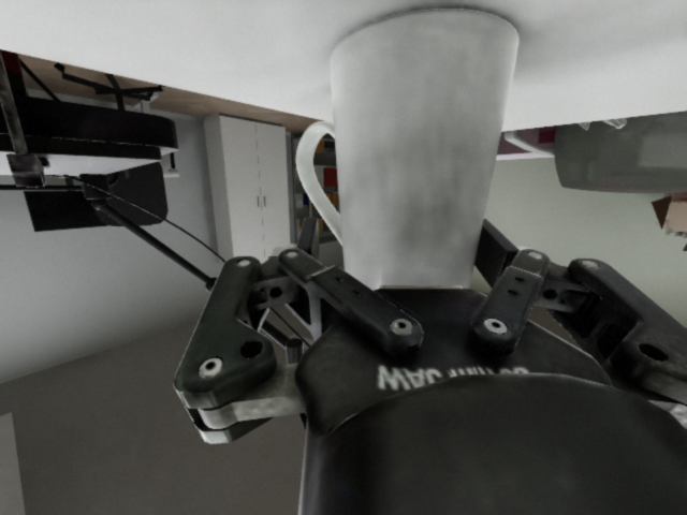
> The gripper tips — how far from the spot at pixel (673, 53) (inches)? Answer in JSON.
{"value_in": 6.0}
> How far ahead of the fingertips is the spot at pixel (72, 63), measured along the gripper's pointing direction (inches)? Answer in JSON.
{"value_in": 0.6}
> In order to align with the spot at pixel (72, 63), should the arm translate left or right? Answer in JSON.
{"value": "left"}
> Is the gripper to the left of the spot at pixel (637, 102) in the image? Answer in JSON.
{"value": true}
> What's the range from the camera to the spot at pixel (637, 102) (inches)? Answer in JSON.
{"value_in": 8.4}
